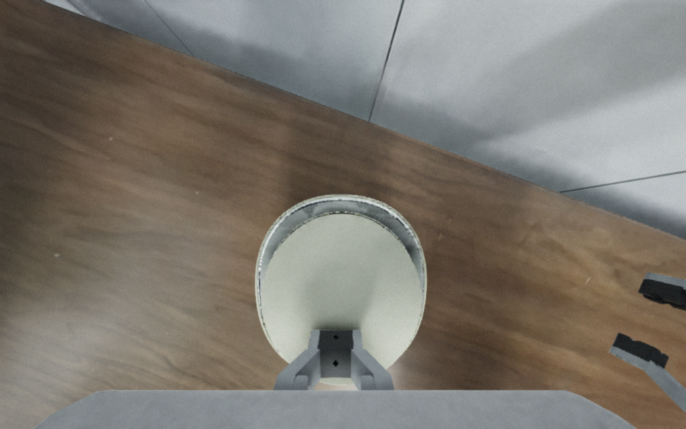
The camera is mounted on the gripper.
Relative to the jaws and in their own frame, point (577, 157) is thirty-six centimetres to the right, eleven centimetres up and twenty-four centimetres forward.
Measured against the claw, point (637, 273) lies right.
Straight-line range from the fingertips to point (56, 271): forty centimetres.
The remaining forward travel before the fingers are even with point (637, 273) is seventeen centimetres.
